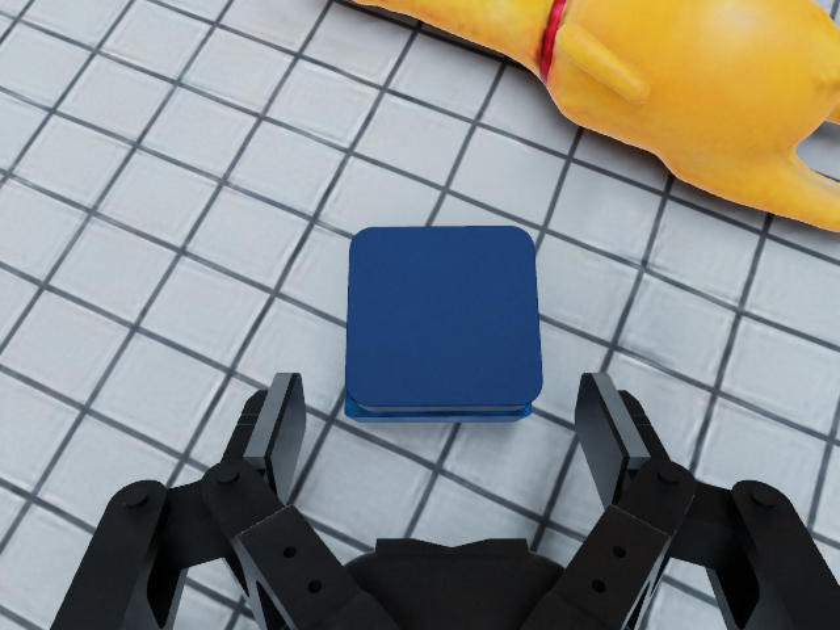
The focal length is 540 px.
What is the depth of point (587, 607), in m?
0.092
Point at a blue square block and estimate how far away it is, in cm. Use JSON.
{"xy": [415, 290], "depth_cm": 18.2}
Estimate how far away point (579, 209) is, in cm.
24.6
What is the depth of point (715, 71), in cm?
19.3
